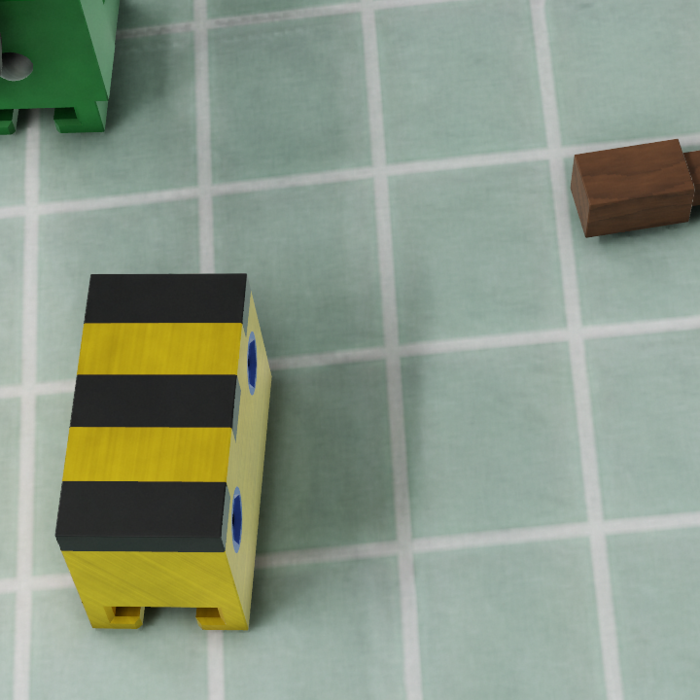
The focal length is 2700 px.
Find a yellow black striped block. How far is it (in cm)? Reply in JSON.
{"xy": [187, 494], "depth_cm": 51.3}
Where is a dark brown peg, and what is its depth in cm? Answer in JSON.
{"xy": [638, 202], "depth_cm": 57.0}
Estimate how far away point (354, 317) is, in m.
0.577
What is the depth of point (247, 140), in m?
0.606
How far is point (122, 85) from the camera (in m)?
0.619
